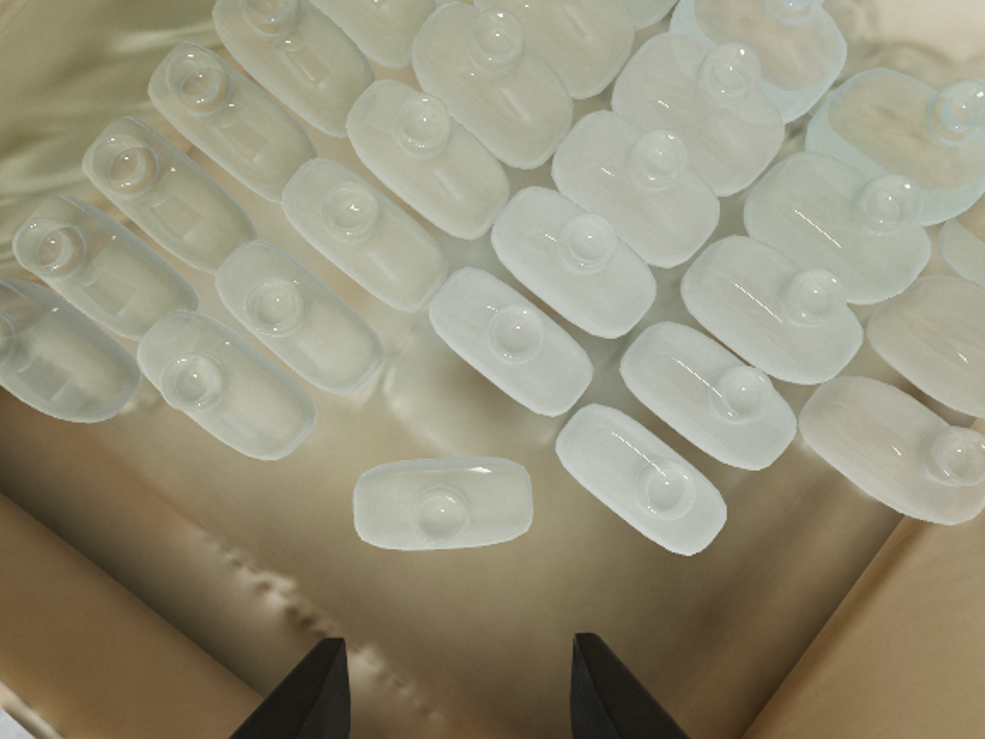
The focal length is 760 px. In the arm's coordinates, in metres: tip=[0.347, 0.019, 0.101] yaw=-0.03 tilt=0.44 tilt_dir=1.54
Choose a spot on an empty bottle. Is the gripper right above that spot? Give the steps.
Empty bottle: pixel (144, 295)
Spot straight below the gripper: (464, 550)
Offset right in the image: about -0.066 m
Offset up in the image: about 0.060 m
Image right, in the arm's axes = (cos(yaw), sin(yaw)) = (cos(-0.03), sin(-0.03)) = (1.000, -0.030)
Image up, in the arm's axes = (-sin(yaw), cos(yaw)) = (0.030, 1.000)
Move = offset right * image right + offset up * image up = -0.066 * (1.000, -0.030) + 0.060 * (0.030, 1.000) = (-0.064, 0.062) m
Target = tip + move = (0.347, 0.019) + (-0.064, 0.062) = (0.283, 0.081) m
Length of the move = sqrt((-0.064)^2 + 0.062^2) = 0.089 m
Lined up (within 0.02 m)? 0.089 >= 0.02, so no
